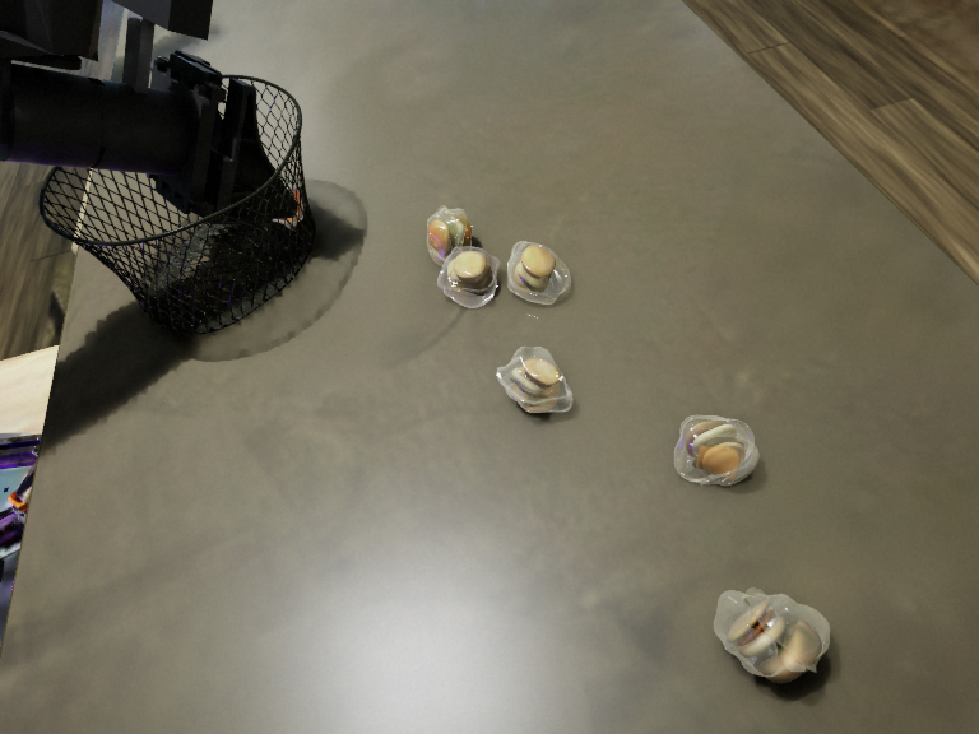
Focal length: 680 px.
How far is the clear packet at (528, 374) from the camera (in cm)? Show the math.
Physical span ≈ 4.3 cm
Opposite edges: (516, 352), (550, 411)
Span in the image = √((550 - 516)² + (411 - 352)²) = 68 px
Depth = focal length · physical span / span in the image = 680 · 4.3 / 68 = 43.0 cm
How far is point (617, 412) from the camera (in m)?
0.43
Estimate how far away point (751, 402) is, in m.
0.42
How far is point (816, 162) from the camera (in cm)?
54.3
